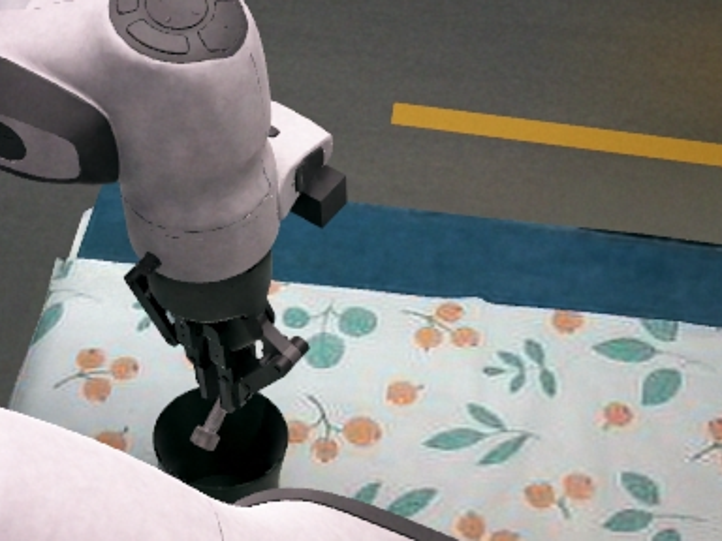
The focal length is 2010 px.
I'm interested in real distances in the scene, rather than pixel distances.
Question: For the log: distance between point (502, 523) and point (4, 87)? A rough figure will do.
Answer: Estimated: 21 inches.

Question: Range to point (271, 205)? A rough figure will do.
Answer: Close to 44 inches.

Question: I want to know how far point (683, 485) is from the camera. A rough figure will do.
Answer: Around 57 inches.

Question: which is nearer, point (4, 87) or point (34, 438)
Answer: Should be point (34, 438).

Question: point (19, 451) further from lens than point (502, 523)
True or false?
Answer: False

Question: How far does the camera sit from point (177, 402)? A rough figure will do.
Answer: Point (177, 402) sits about 53 inches away.

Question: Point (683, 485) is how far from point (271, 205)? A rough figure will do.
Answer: ~18 inches

